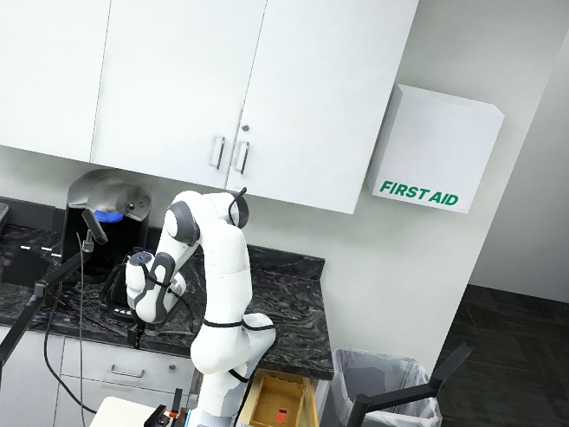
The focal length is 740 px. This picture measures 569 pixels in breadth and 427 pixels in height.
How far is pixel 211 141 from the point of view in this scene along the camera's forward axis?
2.486 m

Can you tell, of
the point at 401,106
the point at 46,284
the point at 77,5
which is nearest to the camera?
the point at 46,284

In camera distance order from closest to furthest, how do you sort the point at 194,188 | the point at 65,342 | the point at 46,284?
the point at 46,284
the point at 65,342
the point at 194,188

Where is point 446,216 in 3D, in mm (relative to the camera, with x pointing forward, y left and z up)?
(3001, -649, -14)

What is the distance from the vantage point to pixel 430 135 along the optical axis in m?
2.706

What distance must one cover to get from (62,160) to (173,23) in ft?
2.690

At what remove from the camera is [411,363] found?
118.44 inches

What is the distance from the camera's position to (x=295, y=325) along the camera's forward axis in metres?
2.744

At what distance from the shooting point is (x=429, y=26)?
2.670m

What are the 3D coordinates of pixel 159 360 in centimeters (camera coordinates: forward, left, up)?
(250.1, 42.1, -49.7)

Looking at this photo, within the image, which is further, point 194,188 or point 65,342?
point 194,188

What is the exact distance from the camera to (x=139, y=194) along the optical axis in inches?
106.66

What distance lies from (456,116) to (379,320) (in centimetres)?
98.1

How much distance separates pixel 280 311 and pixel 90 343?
720 mm

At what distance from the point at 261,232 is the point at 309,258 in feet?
0.732

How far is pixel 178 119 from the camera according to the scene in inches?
96.43

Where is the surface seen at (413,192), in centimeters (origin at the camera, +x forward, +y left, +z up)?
(280.1, -48.3, 7.8)

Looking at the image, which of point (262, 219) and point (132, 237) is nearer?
point (132, 237)

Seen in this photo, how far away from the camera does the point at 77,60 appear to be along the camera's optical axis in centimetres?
235.1

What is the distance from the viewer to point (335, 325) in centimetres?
320.5

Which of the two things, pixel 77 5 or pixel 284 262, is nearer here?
pixel 77 5

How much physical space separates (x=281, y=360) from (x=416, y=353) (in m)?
0.970

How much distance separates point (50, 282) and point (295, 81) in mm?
988
